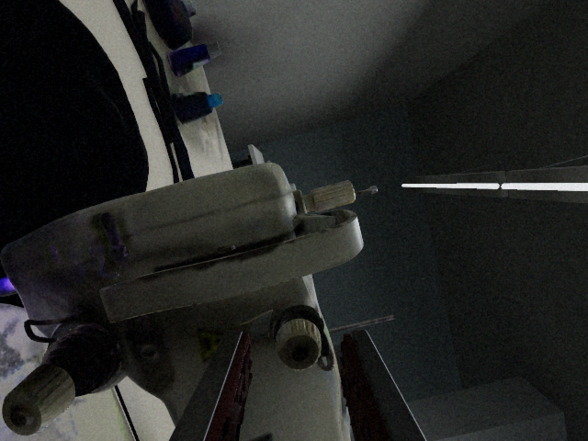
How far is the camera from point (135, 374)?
0.10 m

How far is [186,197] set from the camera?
9.6 cm

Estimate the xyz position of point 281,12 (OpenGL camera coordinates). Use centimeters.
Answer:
(-5.7, 96.4, -118.0)

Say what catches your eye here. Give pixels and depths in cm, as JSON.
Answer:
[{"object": "dark thread cone", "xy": [186, 112], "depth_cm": 58.8}, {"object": "ribbed sewing machine knob", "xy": [323, 195], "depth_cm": 13.8}, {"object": "loose black strip", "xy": [166, 138], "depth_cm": 50.1}, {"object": "blue thread cone", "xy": [196, 60], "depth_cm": 63.3}]

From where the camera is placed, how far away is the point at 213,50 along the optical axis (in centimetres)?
63.2

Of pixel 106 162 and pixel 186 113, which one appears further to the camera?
pixel 186 113

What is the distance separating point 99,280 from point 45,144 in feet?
0.77

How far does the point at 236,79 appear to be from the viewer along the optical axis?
5.629 feet

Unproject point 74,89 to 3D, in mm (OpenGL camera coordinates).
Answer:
(-245, 147, -285)

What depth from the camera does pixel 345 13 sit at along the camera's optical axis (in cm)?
131.8

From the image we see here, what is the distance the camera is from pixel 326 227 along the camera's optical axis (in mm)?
109

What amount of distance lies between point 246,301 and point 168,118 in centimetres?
55.3

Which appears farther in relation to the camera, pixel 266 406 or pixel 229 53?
pixel 229 53

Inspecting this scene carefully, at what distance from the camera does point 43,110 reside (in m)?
0.25

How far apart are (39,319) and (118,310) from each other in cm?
7.5

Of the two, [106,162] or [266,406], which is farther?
[106,162]

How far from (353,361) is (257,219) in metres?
0.06

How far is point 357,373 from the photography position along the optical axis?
0.06 m
